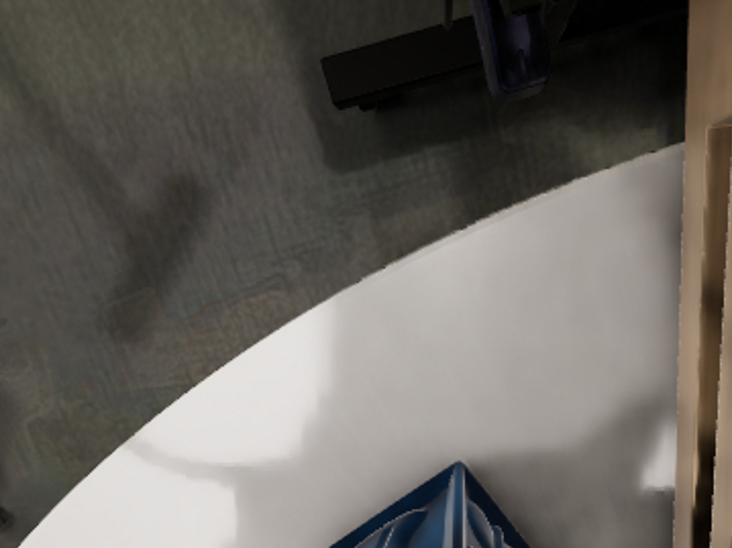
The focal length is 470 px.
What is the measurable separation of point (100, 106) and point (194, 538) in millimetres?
954

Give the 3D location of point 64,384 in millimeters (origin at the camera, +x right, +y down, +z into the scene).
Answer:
(-558, 250, 1034)

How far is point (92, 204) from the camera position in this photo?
3.262 ft

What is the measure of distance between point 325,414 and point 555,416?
7.0 cm

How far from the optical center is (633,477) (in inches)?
4.74

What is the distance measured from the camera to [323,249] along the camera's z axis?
2.979 feet

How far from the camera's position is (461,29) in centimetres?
73.2

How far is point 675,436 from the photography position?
11.8 centimetres

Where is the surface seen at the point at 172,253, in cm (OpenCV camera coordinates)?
(-31.8, -0.3, 96.9)

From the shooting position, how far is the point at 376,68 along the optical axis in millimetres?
759

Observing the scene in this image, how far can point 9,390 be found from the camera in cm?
105.9

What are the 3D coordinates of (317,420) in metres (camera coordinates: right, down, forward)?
(-0.012, 0.048, 0.142)

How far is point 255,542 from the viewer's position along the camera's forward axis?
0.148 meters

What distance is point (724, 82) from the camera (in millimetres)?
98
